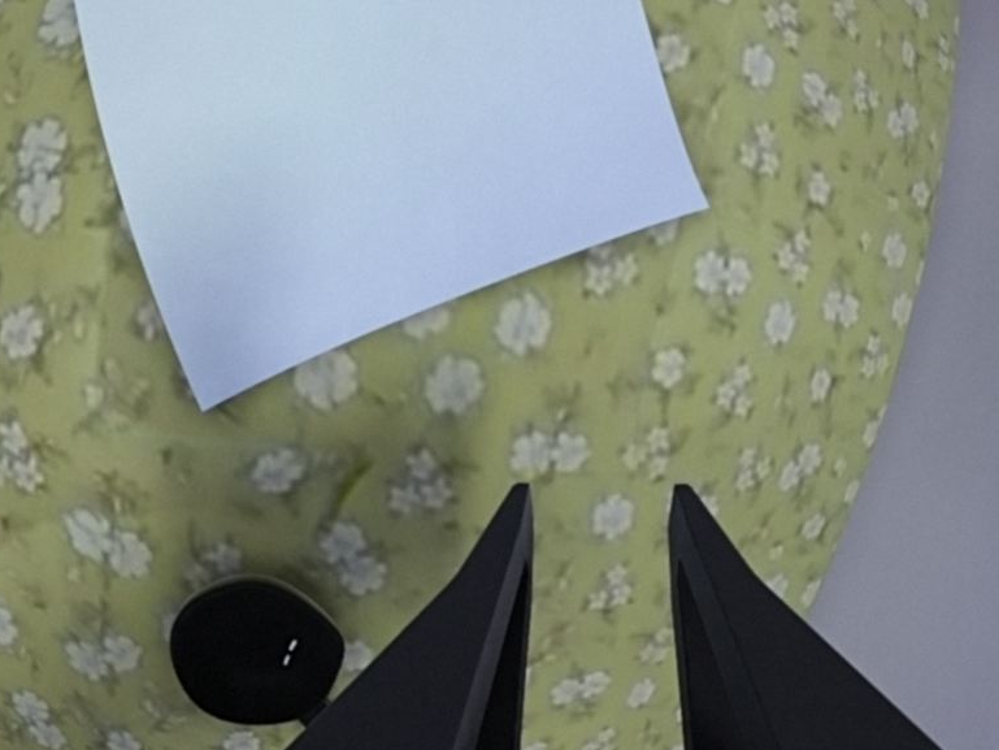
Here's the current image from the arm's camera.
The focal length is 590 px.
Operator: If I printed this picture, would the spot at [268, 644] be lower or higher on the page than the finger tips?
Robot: Lower.
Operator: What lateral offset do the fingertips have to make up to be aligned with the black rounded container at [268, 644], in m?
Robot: 0.132 left
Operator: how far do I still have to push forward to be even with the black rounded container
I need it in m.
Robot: 0.013
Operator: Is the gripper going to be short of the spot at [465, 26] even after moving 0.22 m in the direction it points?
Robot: No.
